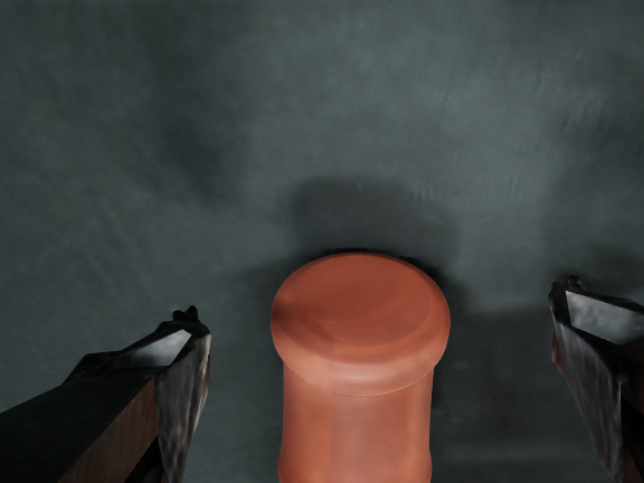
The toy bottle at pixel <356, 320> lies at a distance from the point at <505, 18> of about 2.0 inches.
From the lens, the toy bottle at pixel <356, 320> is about 5.6 inches away.
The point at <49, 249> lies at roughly 7.2 inches from the camera.
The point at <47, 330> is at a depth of 7.7 inches.
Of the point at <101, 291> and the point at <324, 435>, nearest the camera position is the point at <324, 435>.
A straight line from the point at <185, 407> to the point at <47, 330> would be 3.1 inches long.
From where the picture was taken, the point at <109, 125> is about 6.3 inches away.
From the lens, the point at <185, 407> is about 5.1 inches away.
